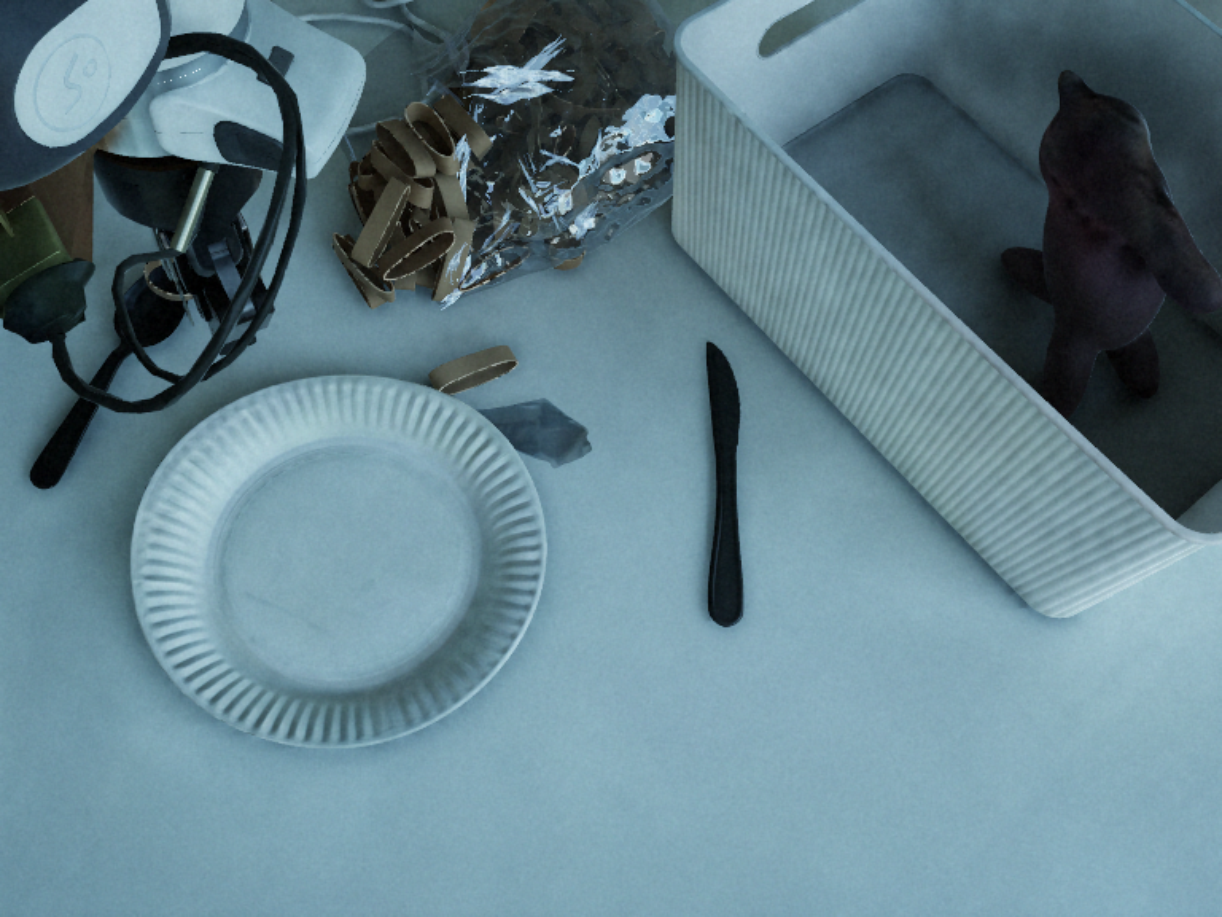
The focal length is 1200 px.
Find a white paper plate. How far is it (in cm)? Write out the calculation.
Position in the image: (334, 618)
Edge pixels: (129, 561), (545, 561)
Size in pixels = 545 − 129 = 416 px
True size ≈ 22.2 cm
Depth = focal length × true size ÷ size in pixels = 1200 × 22.2 ÷ 416 = 64.0 cm
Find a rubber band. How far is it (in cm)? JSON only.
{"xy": [425, 187], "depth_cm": 72.2}
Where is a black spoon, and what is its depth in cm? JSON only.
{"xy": [59, 454], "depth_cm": 67.7}
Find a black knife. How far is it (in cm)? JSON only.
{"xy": [724, 602], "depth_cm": 67.5}
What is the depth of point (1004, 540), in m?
0.670
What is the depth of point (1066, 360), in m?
0.721
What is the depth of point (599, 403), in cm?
73.0
